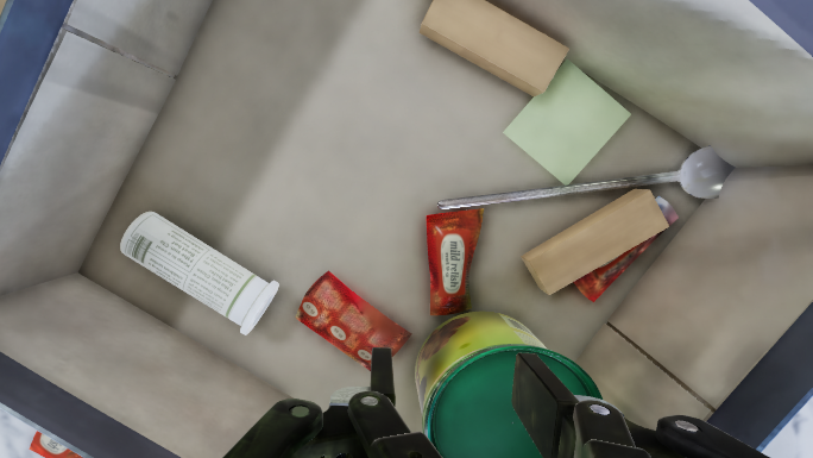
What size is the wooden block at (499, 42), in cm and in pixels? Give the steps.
Physical size ≈ 7.5 cm
Endpoints: (431, 4), (555, 74)
Apparent size = √((555 − 431)² + (74 − 4)²) = 142 px
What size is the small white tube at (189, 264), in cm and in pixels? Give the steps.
Physical size ≈ 7.4 cm
Endpoints: (128, 226), (240, 296)
Apparent size = √((240 − 128)² + (296 − 226)²) = 132 px
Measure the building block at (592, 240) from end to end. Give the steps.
Physical size ≈ 7.7 cm
Endpoints: (532, 275), (657, 204)
Apparent size = √((657 − 532)² + (275 − 204)²) = 144 px
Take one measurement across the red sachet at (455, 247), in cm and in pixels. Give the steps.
Physical size ≈ 6.2 cm
Endpoints: (454, 211), (458, 312)
Apparent size = √((458 − 454)² + (312 − 211)²) = 101 px
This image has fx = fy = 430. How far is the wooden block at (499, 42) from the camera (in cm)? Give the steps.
Distance from the camera = focal length × physical size / apparent size = 430 × 7.5 / 142 = 22.7 cm
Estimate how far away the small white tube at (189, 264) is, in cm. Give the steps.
Distance from the camera = focal length × physical size / apparent size = 430 × 7.4 / 132 = 24.1 cm
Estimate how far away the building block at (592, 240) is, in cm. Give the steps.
Distance from the camera = focal length × physical size / apparent size = 430 × 7.7 / 144 = 23.0 cm
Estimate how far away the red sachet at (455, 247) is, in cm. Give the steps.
Distance from the camera = focal length × physical size / apparent size = 430 × 6.2 / 101 = 26.4 cm
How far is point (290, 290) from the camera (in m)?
0.278
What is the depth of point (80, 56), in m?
0.179
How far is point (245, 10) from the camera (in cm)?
24.6
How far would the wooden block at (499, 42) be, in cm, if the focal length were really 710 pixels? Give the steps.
Distance from the camera = focal length × physical size / apparent size = 710 × 7.5 / 142 = 37.5 cm
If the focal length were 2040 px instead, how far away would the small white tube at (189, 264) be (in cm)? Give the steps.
Distance from the camera = focal length × physical size / apparent size = 2040 × 7.4 / 132 = 114.4 cm
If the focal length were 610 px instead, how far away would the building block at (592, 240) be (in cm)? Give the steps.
Distance from the camera = focal length × physical size / apparent size = 610 × 7.7 / 144 = 32.6 cm
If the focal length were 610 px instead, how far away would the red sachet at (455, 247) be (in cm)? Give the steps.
Distance from the camera = focal length × physical size / apparent size = 610 × 6.2 / 101 = 37.4 cm
